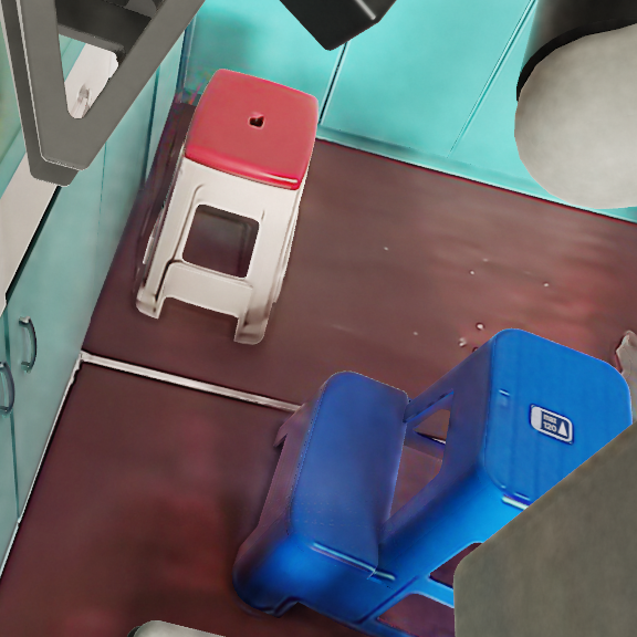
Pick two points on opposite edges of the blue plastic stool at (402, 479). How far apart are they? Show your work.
True size ≈ 69.6 cm
Endpoints: (272, 615), (540, 337)
Apparent size = √((540 − 272)² + (615 − 337)²) = 386 px
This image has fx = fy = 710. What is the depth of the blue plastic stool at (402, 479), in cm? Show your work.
Depth = focal length × true size / apparent size = 710 × 69.6 / 386 = 128.0 cm
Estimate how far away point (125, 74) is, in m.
0.23
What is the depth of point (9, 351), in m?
0.92
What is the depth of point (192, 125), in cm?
149.2
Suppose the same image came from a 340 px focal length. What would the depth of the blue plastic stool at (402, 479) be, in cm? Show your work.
Depth = focal length × true size / apparent size = 340 × 69.6 / 386 = 61.3 cm
